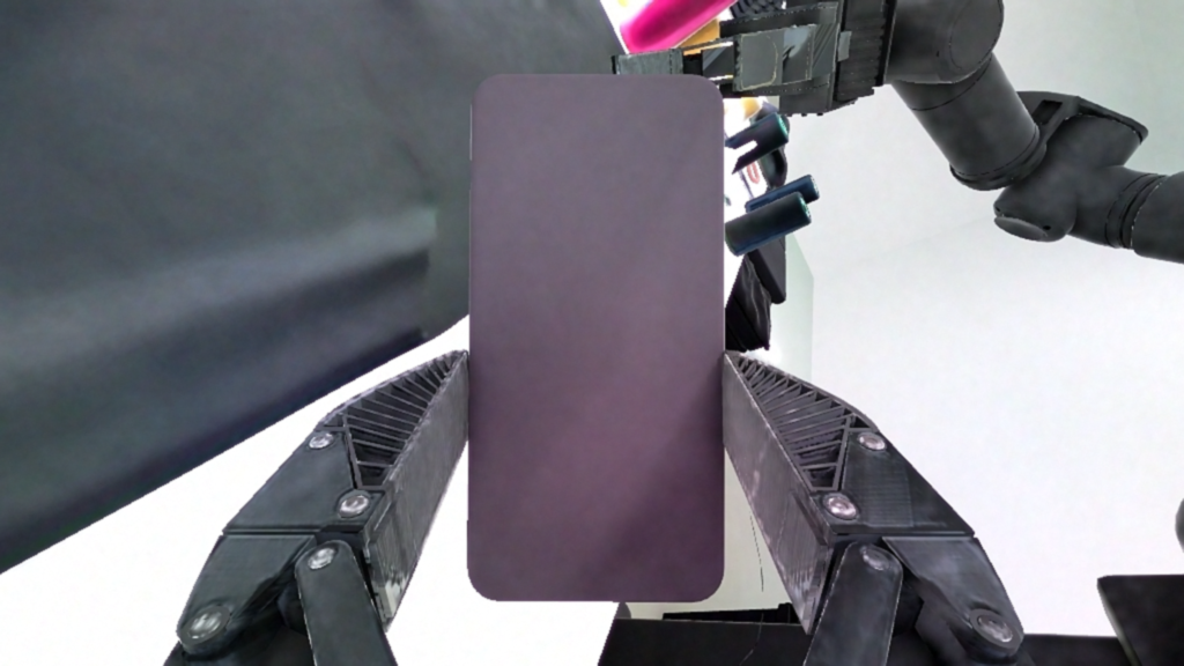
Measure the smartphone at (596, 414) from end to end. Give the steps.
True span ≈ 15.9 cm
Edges: (596, 74), (596, 602)
Span in the image = 602 - 74 = 528 px
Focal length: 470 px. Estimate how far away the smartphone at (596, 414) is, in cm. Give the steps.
Distance = focal length × true span / span in the image = 470 × 15.9 / 528 = 14.2 cm
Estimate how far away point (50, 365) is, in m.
0.131
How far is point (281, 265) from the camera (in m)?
0.189
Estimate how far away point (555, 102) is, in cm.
14.3
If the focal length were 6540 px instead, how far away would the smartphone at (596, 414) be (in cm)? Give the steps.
Distance = focal length × true span / span in the image = 6540 × 15.9 / 528 = 196.9 cm
